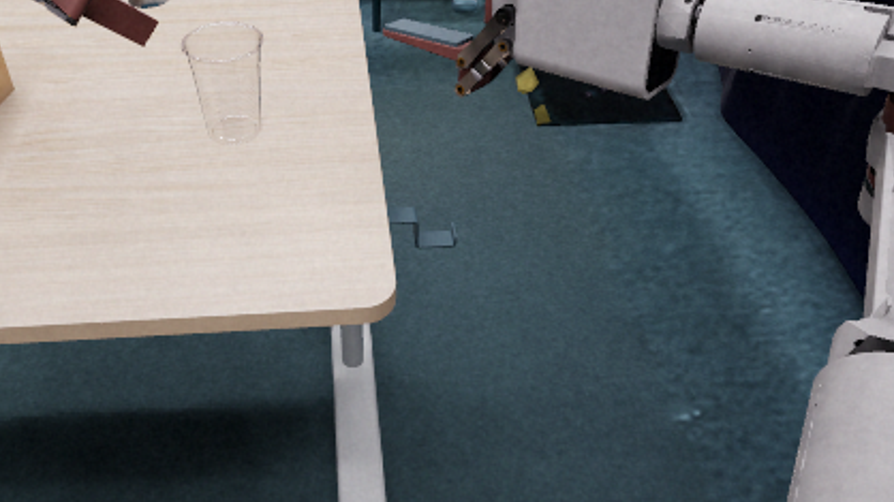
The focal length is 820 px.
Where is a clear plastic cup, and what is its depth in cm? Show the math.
Position in the image: (232, 107)
Edge pixels: (222, 21), (222, 145)
Span in pixels = 145 - 21 = 124 px
Real span ~ 10.9 cm
Depth = focal length * real span / span in pixels = 820 * 10.9 / 124 = 72.1 cm
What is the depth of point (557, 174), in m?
1.776
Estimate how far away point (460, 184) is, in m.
1.754
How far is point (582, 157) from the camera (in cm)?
182.1
